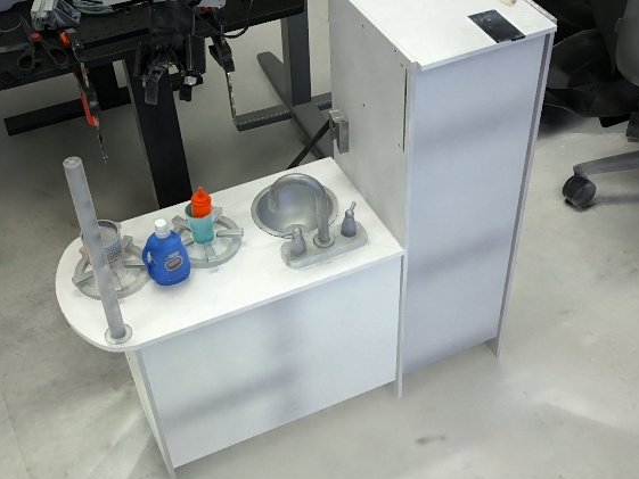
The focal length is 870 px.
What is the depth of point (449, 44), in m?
1.310
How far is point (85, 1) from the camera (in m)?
1.636
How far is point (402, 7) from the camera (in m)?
1.392
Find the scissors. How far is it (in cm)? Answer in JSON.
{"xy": [31, 36], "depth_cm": 158.2}
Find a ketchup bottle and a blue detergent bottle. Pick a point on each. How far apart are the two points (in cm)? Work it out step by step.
Ketchup bottle: pixel (198, 201), depth ≈ 148.9 cm
Blue detergent bottle: pixel (173, 257), depth ≈ 145.8 cm
Offset in the image plane ≈ 10.3 cm
Depth offset = 148.9 − 145.8 = 3.1 cm
Straight-line distance = √(offset in the image plane² + depth offset²) = √(10.3² + 3.1²) = 10.8 cm
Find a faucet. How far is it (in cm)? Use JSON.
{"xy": [312, 184], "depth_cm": 144.6}
